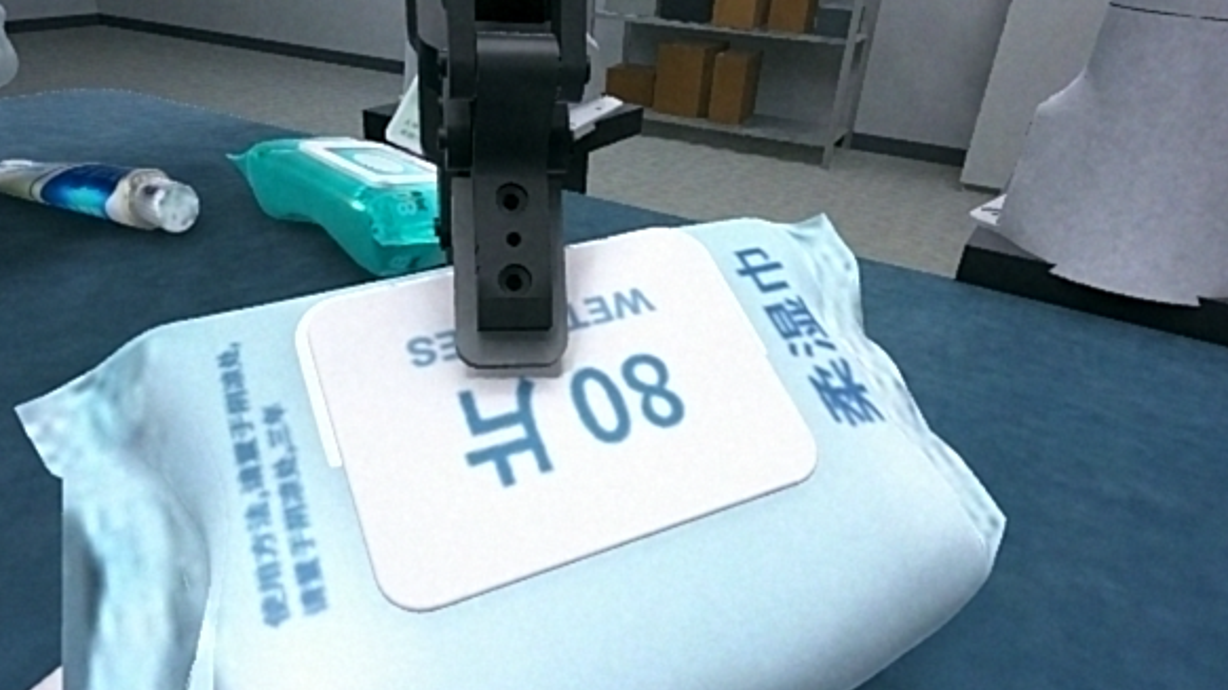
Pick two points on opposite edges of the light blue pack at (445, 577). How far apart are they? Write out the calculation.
Physical size ≈ 19.3 cm
Edges: (61, 656), (970, 470)
Size in the image = √((970 − 61)² + (656 − 470)²) = 928 px
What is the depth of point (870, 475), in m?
0.17
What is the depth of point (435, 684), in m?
0.14
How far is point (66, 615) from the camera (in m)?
0.15
